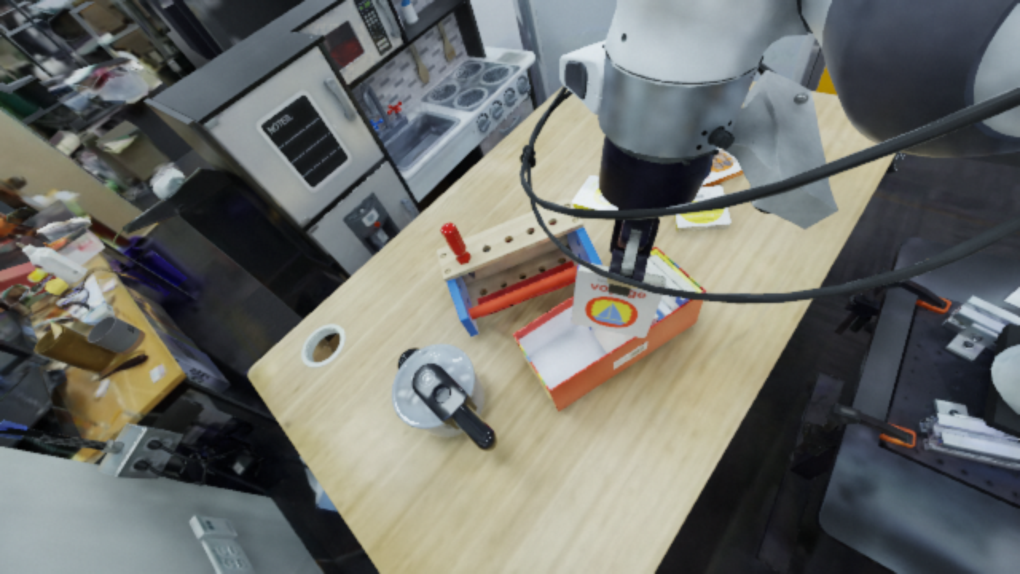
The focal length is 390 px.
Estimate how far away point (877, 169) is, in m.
0.712
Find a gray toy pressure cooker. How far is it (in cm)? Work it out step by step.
Location: (475, 429)
Edge pixels: (458, 408), (497, 440)
Span in the image = sqrt((497 - 458)^2 + (440 - 408)^2) = 50 px
True span: about 6.7 cm
Distance = focal length * true span / span in the image = 390 * 6.7 / 50 = 52.3 cm
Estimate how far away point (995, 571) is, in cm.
50.1
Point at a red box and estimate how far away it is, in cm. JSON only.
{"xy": [558, 353], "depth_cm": 65.5}
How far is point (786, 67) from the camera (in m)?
1.328
